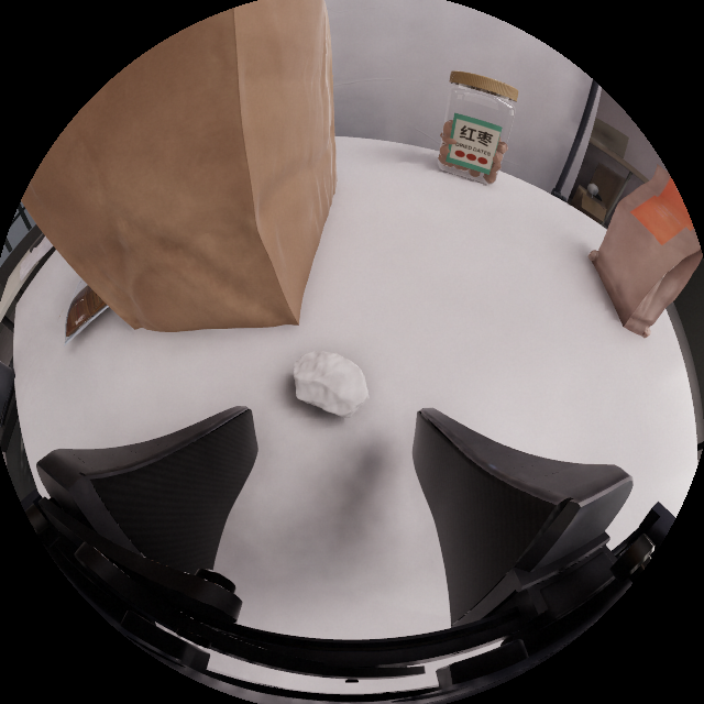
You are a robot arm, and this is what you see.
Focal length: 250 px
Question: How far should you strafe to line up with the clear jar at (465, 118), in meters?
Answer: From here, 0.148 meters right.

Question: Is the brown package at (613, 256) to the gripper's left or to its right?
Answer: Right, no doubt.

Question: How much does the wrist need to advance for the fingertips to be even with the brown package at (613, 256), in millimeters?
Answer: Approx. 92 millimeters.

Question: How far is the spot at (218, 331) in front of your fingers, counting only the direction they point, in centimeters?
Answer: It's 6.0 centimeters.

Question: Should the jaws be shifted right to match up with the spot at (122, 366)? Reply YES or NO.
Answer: NO

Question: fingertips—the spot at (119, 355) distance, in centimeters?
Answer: Around 18.0 centimeters to the spot at (119, 355).

